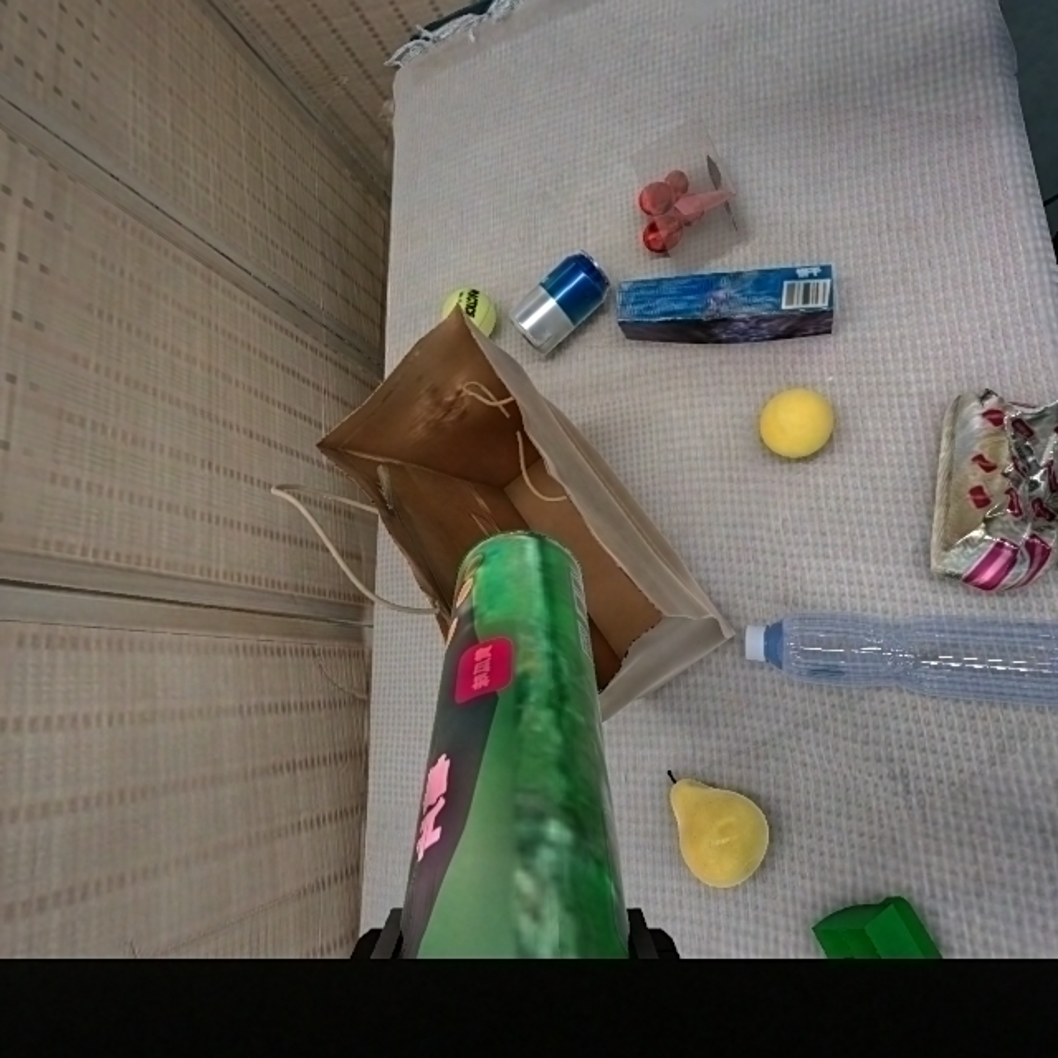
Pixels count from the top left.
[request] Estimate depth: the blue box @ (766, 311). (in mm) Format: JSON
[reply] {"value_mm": 601}
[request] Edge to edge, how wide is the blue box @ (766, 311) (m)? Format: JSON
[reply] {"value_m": 0.070}
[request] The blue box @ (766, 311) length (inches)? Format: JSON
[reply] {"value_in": 8.1}
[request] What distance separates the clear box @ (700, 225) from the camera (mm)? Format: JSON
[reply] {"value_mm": 631}
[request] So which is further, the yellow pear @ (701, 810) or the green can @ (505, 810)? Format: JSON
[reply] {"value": "yellow pear"}
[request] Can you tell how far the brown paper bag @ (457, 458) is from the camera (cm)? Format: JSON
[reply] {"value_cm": 62.5}
